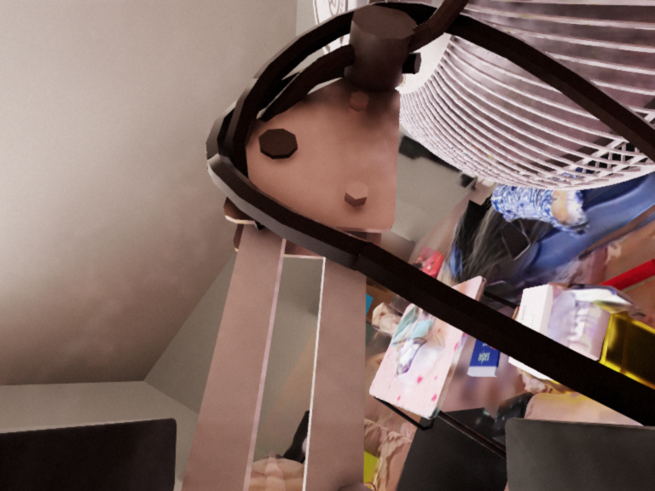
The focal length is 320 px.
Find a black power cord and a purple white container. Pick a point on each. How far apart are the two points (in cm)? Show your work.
Black power cord: at (586, 89), depth ≈ 8.4 cm
Purple white container: at (408, 368), depth ≈ 86.5 cm
Offset across the image ≈ 39.8 cm
Depth offset = 86.5 − 8.4 = 78.1 cm
Total distance = √(offset across the image² + depth offset²) = √(39.8² + 78.1²) = 87.7 cm
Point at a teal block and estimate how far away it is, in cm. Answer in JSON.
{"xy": [402, 326], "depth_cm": 121.2}
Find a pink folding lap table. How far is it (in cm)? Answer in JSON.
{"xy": [420, 397], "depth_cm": 82.4}
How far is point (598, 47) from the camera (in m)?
0.103
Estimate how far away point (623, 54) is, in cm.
10.3
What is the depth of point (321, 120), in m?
0.088
